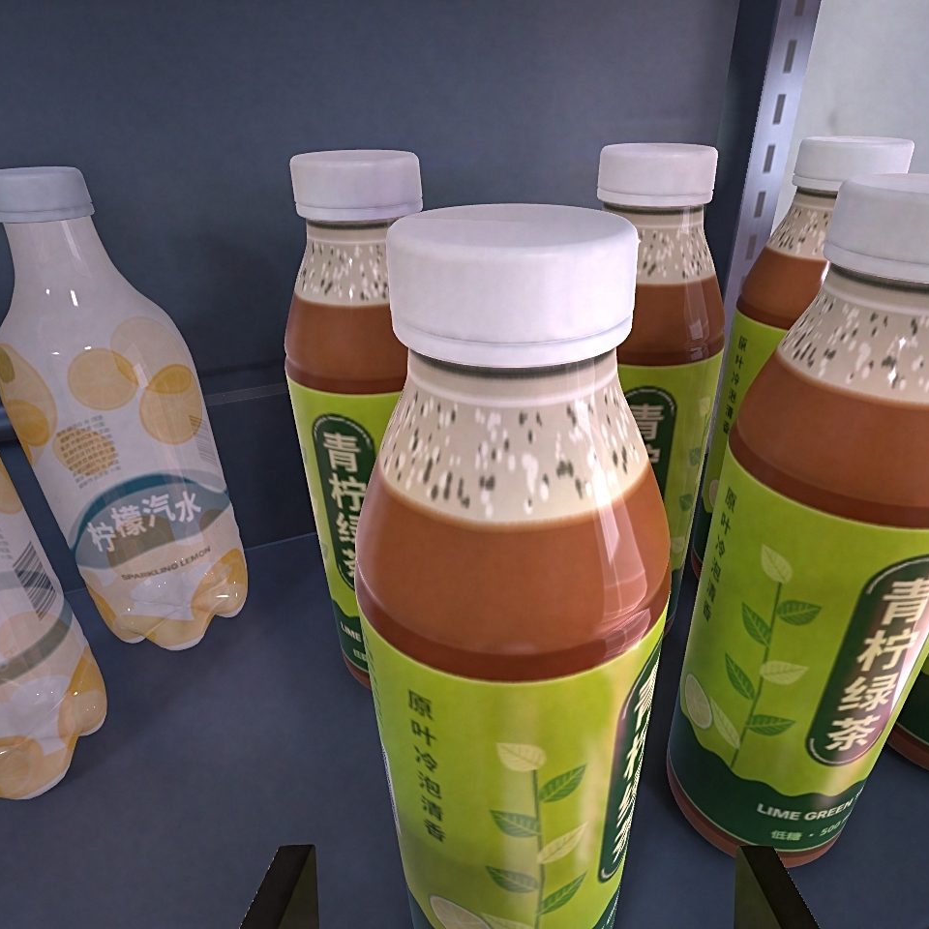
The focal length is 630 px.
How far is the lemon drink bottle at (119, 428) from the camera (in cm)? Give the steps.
Real size ≈ 19.0 cm
Edge pixels: (0, 169), (209, 623)
Size in the image = √((209 − 0)² + (623 − 169)²) = 500 px
Depth = focal length × real size ÷ size in the image = 630 × 19.0 ÷ 500 = 23.9 cm
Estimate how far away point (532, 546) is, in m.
0.097
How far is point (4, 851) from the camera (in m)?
0.224
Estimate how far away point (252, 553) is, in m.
0.366
